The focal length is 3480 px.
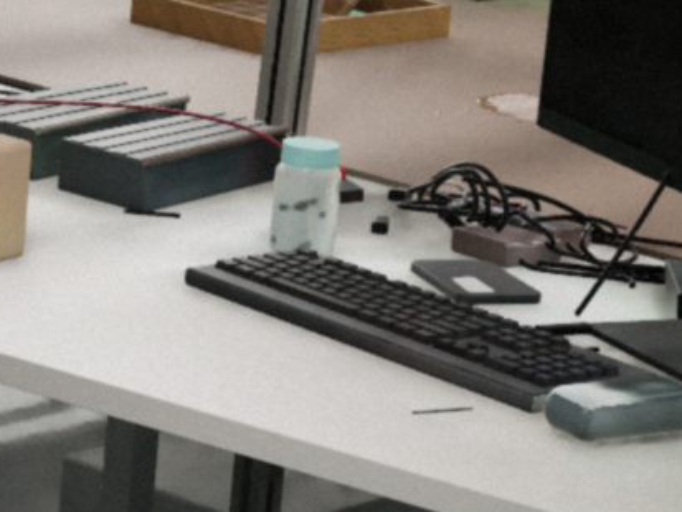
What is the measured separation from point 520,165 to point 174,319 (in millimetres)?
765

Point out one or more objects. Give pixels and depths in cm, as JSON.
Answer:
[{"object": "keyboard", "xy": [383, 306], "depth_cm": 290.0}, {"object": "jar", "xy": [316, 177], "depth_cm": 309.9}]

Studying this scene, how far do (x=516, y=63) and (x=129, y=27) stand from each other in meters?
0.458

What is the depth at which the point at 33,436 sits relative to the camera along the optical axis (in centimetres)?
492.3

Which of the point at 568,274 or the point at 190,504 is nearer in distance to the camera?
the point at 568,274

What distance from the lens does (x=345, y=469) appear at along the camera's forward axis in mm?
2559

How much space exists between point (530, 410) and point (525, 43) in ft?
5.247

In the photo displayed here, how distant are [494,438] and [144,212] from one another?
0.688m

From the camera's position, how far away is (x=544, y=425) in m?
2.676

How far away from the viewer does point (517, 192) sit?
10.547 ft

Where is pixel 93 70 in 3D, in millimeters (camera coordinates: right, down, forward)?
(-273, -205, 3834)

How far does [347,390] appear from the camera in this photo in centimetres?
271.8

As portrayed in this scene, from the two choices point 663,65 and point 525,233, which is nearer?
point 663,65

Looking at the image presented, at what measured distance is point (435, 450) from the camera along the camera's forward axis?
2585mm

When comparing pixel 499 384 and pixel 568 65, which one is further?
pixel 568 65

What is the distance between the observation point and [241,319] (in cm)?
289.6

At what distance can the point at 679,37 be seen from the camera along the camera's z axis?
9.440ft

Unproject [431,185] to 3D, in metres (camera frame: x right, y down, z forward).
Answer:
(0.086, -0.066, 3.282)
